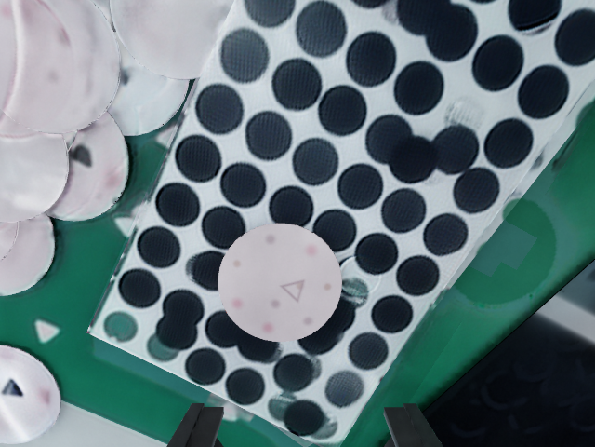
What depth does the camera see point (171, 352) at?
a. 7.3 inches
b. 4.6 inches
b
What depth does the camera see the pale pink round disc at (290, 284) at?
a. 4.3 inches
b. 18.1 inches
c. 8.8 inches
a
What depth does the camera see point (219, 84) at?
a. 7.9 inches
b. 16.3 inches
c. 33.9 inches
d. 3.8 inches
d
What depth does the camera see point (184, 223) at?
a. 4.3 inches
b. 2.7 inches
a
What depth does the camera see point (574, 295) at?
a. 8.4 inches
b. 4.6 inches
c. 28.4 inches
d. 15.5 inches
b
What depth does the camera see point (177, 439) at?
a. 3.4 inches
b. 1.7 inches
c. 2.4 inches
a
